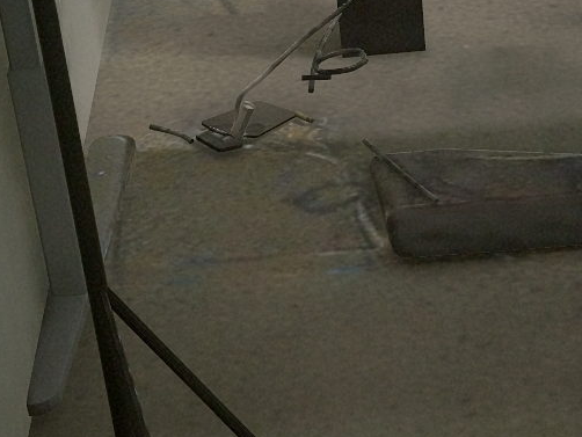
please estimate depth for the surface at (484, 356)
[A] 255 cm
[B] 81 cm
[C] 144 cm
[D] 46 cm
A
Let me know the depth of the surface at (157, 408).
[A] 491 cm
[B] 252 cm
B
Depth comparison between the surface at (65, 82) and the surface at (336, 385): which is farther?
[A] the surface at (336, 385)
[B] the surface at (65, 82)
A
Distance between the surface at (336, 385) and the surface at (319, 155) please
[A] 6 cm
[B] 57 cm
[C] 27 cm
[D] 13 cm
B
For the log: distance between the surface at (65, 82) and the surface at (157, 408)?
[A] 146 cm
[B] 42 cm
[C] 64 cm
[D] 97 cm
C
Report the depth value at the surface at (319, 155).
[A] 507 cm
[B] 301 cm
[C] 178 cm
B
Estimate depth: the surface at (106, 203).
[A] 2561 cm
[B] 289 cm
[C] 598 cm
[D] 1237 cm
B
